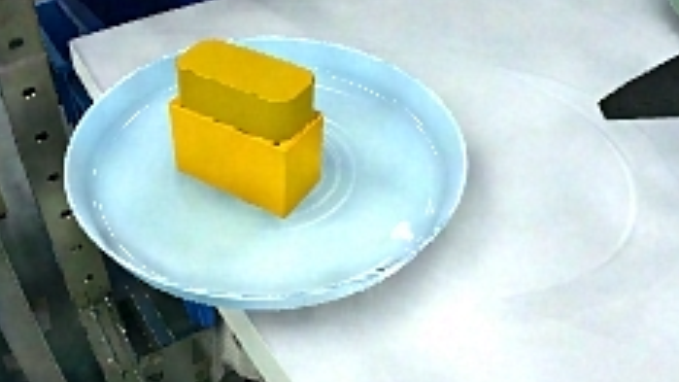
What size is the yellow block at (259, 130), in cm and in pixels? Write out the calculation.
Physical size ≈ 6.8 cm
Edge pixels: (172, 102), (320, 151)
Size in pixels = √((320 − 172)² + (151 − 102)²) = 156 px
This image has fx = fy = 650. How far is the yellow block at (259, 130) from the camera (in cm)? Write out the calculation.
Distance from the camera = focal length × physical size ÷ size in pixels = 650 × 6.8 ÷ 156 = 28.3 cm
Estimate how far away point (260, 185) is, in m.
0.275
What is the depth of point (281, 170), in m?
0.263
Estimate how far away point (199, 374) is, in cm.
68.5
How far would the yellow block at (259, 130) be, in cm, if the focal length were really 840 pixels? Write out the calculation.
Distance from the camera = focal length × physical size ÷ size in pixels = 840 × 6.8 ÷ 156 = 36.6 cm
